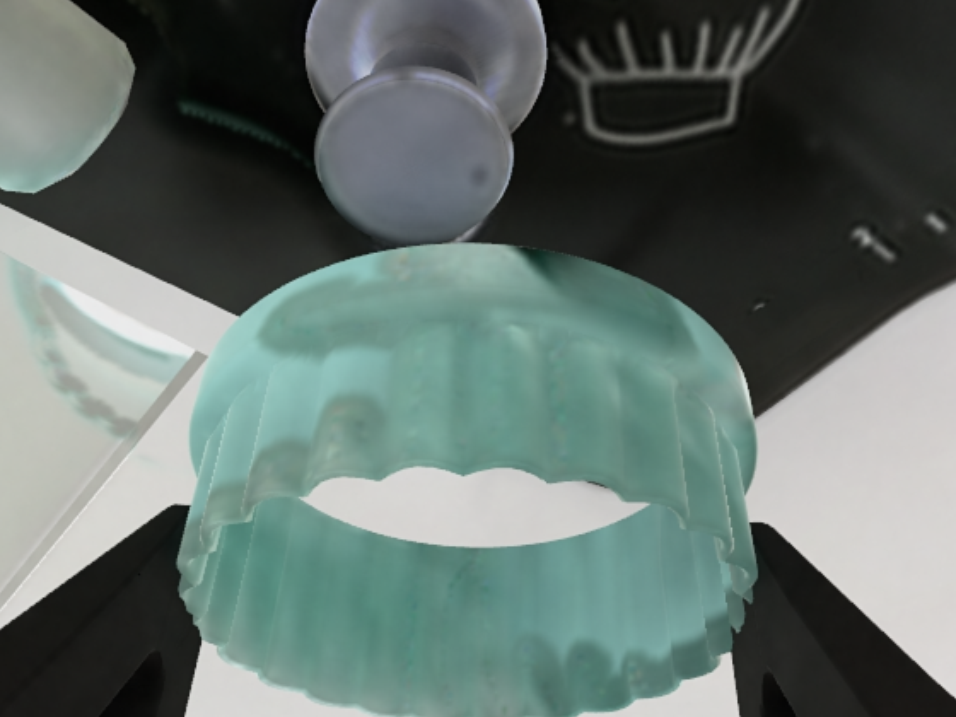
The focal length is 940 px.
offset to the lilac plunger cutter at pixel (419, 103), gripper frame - left: 0.2 inches; up: 1.8 inches; forward: 0.8 inches
